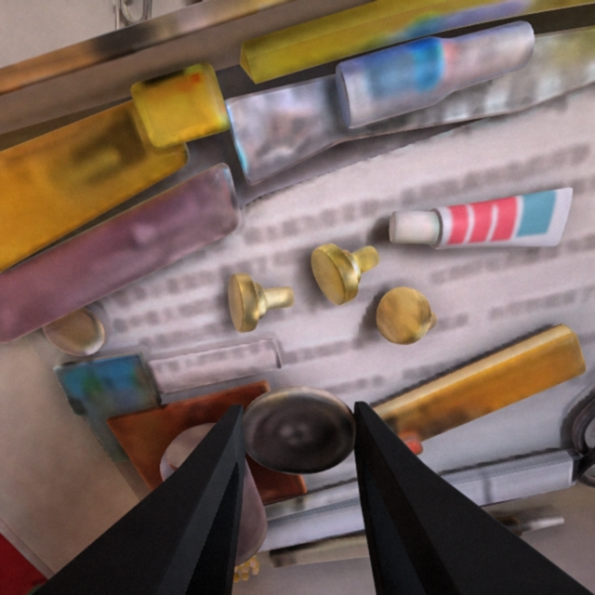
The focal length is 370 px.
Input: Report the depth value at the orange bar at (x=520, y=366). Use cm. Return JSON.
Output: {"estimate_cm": 12.4}
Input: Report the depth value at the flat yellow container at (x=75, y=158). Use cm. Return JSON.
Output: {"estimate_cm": 8.8}
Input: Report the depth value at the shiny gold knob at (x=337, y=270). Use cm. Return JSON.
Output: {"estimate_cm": 9.9}
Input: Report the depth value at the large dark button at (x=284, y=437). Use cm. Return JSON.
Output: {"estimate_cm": 10.5}
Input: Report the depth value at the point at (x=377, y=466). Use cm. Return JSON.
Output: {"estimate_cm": 7.8}
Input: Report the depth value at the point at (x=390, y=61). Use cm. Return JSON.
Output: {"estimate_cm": 7.6}
